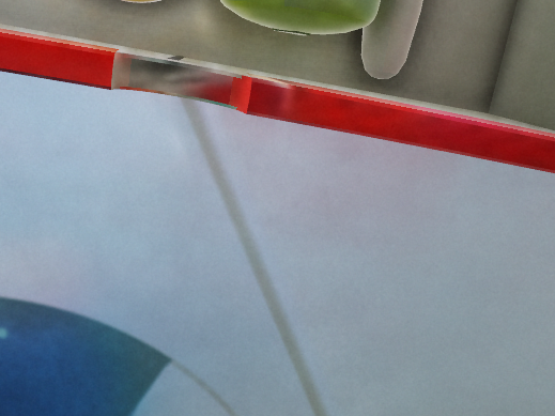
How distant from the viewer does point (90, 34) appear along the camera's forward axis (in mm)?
197

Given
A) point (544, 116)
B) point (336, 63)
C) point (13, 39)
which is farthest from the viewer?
point (336, 63)

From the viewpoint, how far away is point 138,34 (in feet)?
0.652

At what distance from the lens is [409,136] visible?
0.109 meters

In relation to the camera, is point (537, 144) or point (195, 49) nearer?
point (537, 144)

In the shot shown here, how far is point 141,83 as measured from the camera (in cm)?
11.1

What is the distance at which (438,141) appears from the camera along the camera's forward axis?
0.110m

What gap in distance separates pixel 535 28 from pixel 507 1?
1.7 centimetres

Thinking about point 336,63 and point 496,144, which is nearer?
point 496,144

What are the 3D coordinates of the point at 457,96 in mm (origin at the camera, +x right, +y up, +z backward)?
(56, 35, -216)

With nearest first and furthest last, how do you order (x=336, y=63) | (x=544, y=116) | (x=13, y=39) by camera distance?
(x=13, y=39) < (x=544, y=116) < (x=336, y=63)

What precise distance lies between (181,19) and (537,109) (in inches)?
4.07

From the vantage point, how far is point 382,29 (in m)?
0.193

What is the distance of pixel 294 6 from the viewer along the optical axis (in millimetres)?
162

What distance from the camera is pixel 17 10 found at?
0.632 feet

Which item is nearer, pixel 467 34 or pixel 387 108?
pixel 387 108

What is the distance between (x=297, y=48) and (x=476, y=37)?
2.17 inches

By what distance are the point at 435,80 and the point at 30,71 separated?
0.143 metres

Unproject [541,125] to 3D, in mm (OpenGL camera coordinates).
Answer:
(71, 22, -188)

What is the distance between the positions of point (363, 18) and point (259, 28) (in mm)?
42

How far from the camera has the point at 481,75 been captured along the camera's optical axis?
0.705 feet

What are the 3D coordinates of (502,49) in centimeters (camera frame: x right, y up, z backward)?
(6.9, 4.9, -21.4)

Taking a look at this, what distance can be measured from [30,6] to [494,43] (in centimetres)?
13.9
